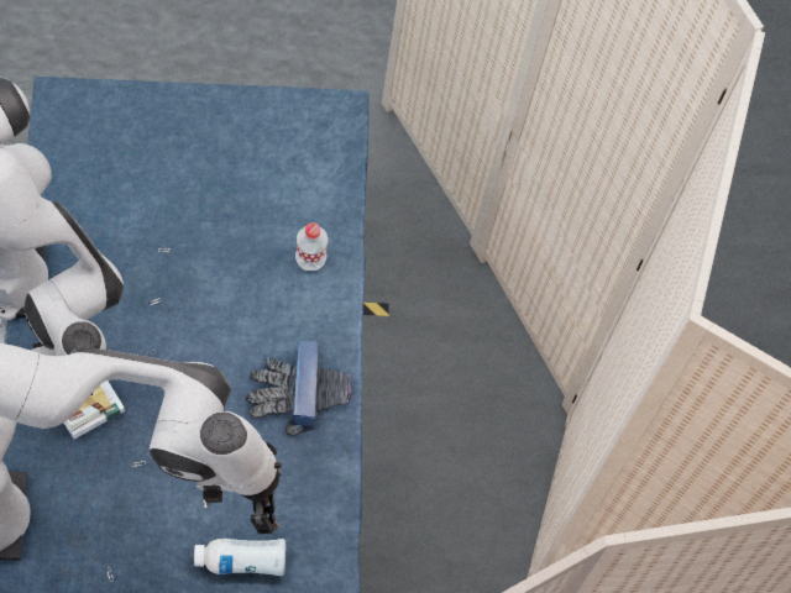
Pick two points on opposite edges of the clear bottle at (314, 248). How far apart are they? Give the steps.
True size ≈ 6.0 cm
Endpoints: (296, 247), (326, 249)
Size in pixels = √((326 − 296)² + (249 − 247)²) = 30 px
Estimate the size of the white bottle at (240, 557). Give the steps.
True size ≈ 15.3 cm
Endpoints: (204, 557), (285, 557)
Size in pixels = 285 − 204 = 81 px
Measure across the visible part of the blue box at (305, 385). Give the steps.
True size ≈ 17.1 cm
Endpoints: (303, 426), (308, 341)
Size in pixels = √((308 − 303)² + (426 − 341)²) = 85 px
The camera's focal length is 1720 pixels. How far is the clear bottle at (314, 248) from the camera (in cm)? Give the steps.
Distance = focal length × true size / size in pixels = 1720 × 6.0 / 30 = 344.0 cm
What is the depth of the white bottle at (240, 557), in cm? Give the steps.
Distance = focal length × true size / size in pixels = 1720 × 15.3 / 81 = 324.9 cm
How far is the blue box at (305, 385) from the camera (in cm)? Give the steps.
Distance = focal length × true size / size in pixels = 1720 × 17.1 / 85 = 346.0 cm
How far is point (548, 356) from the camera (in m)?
4.217
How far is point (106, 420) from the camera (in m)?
3.374
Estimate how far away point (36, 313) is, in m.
3.044
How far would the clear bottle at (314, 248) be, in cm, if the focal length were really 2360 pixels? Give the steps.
Distance = focal length × true size / size in pixels = 2360 × 6.0 / 30 = 472.0 cm
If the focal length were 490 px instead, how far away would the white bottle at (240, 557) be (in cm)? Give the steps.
Distance = focal length × true size / size in pixels = 490 × 15.3 / 81 = 92.6 cm
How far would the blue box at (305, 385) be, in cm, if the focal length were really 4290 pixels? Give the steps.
Distance = focal length × true size / size in pixels = 4290 × 17.1 / 85 = 863.0 cm
